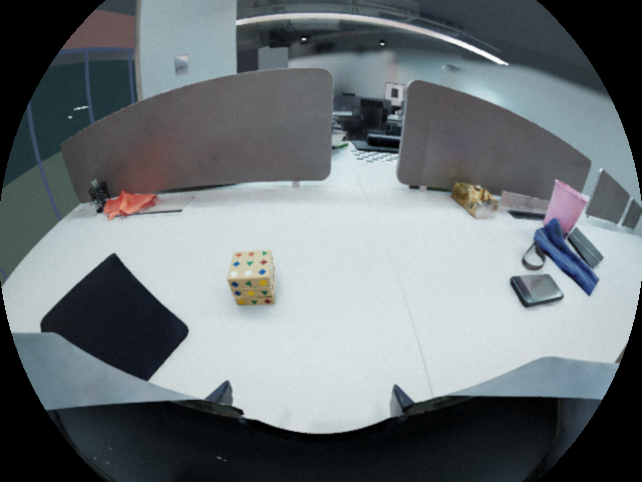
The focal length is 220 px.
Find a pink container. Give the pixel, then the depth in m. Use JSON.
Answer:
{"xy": [567, 211], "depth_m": 0.396}

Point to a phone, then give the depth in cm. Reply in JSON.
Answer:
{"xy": [531, 289], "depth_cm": 29.1}

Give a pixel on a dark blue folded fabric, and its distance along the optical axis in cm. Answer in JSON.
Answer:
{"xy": [545, 242], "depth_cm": 41.1}

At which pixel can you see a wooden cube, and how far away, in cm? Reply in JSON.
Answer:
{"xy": [250, 266], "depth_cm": 28.7}

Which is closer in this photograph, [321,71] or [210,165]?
[321,71]

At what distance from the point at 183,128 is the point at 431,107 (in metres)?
0.71

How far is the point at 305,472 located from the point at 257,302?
1.022 ft

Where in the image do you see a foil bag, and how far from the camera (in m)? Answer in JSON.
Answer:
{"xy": [476, 204], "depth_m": 0.522}

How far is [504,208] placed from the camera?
604 millimetres

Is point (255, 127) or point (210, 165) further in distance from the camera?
point (210, 165)

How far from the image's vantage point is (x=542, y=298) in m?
0.27

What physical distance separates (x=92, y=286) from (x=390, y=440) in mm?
566

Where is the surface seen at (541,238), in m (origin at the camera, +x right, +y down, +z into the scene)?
(0.646, -0.007, 0.425)

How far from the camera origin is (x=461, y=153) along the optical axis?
56.0cm

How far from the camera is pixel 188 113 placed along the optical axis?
480mm

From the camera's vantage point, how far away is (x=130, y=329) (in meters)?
0.23

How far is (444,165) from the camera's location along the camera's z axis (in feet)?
1.93

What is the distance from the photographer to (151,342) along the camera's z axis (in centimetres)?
22.7

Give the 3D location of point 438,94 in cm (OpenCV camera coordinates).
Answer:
(32.5, -40.2, 46.1)

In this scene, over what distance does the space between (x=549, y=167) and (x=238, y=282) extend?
3.780 ft

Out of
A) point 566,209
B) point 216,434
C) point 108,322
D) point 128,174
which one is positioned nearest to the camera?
point 216,434

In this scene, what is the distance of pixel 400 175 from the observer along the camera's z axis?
0.62 meters
